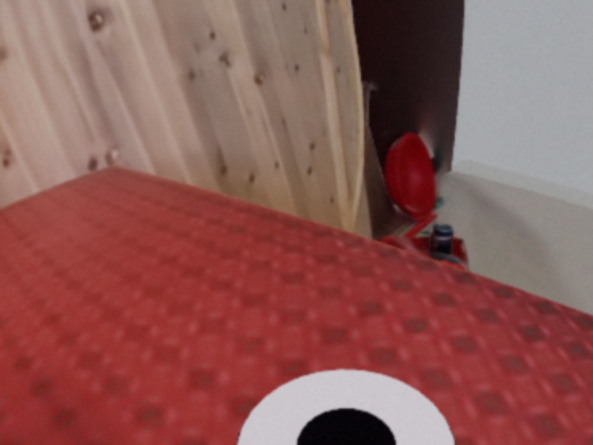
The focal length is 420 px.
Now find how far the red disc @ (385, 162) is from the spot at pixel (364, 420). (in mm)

1933

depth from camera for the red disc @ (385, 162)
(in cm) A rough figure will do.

192

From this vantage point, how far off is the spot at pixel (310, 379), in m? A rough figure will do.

0.06

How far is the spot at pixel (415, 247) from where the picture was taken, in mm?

1552

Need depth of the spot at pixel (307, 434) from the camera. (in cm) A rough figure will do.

5

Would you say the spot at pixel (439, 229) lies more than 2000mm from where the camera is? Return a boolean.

false

